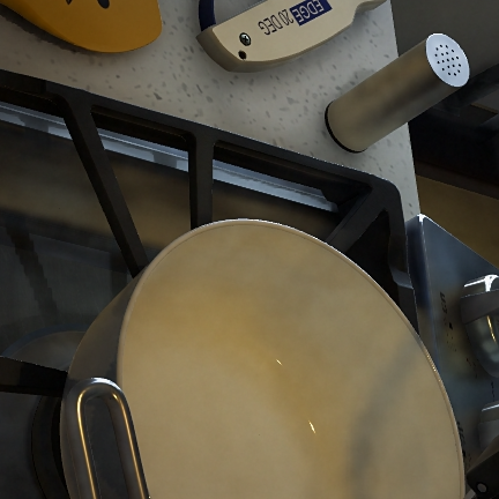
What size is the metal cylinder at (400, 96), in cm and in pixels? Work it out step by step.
Real span ≈ 8.4 cm
Edges: (334, 141), (465, 54)
Span in pixels = √((465 - 334)² + (141 - 54)²) = 157 px
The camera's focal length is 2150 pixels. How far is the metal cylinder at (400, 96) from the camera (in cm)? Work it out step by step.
Distance = focal length × real span / span in pixels = 2150 × 8.4 / 157 = 115.0 cm
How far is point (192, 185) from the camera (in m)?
0.973
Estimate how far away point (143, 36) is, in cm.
104.4
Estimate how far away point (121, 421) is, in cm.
73.5
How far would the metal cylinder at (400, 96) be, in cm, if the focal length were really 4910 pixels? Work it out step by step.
Distance = focal length × real span / span in pixels = 4910 × 8.4 / 157 = 262.7 cm
